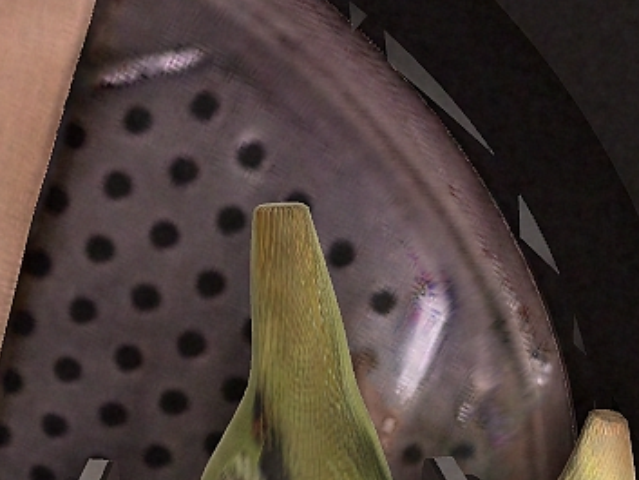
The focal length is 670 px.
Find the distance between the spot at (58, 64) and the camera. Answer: That's 14.0 cm.
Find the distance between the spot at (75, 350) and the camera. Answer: That's 16.3 cm.
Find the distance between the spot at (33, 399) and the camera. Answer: That's 16.2 cm.
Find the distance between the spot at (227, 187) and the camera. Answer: That's 16.4 cm.
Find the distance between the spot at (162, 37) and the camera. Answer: That's 15.7 cm.
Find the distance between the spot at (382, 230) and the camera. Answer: That's 17.2 cm.
